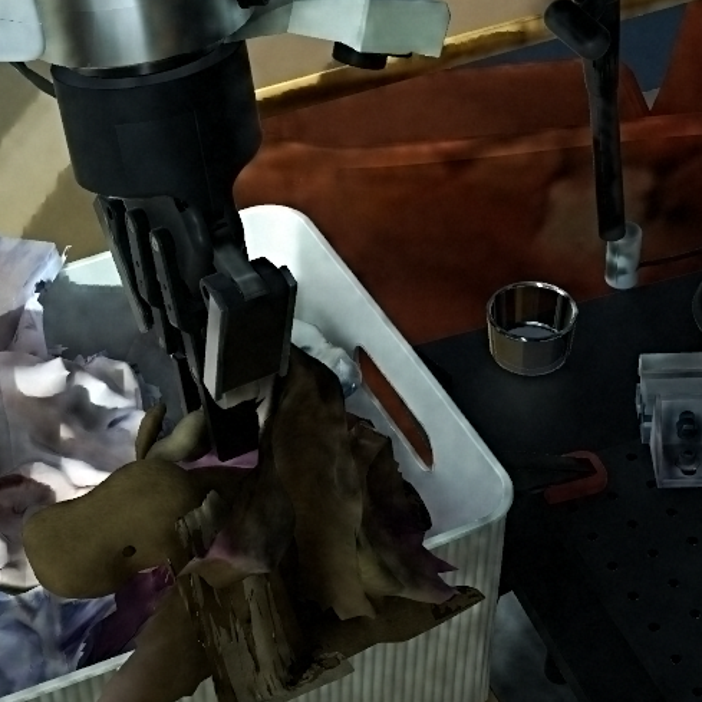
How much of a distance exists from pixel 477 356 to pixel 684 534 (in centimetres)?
20.3

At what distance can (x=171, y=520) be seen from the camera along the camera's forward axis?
875 millimetres

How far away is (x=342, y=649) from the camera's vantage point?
98.5 centimetres

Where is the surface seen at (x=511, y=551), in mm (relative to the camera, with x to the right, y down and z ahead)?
(93, 116, 1281)

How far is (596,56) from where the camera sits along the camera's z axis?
1308 millimetres

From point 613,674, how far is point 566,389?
0.231 meters

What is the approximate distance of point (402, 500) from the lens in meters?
1.005

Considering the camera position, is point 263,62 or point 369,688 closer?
point 369,688

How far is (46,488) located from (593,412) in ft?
1.305

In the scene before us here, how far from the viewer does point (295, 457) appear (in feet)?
3.102

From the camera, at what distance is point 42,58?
2.670 feet

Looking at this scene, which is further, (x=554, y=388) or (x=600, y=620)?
(x=554, y=388)

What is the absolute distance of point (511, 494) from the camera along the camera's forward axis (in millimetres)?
1113

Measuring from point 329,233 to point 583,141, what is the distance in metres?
0.195

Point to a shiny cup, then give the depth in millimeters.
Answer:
(549,319), 1421 millimeters

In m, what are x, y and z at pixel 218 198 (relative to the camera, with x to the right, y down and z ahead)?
(-0.050, -0.057, 0.836)

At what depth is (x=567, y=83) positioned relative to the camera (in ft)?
7.262

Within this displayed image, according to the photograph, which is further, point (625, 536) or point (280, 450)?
point (625, 536)
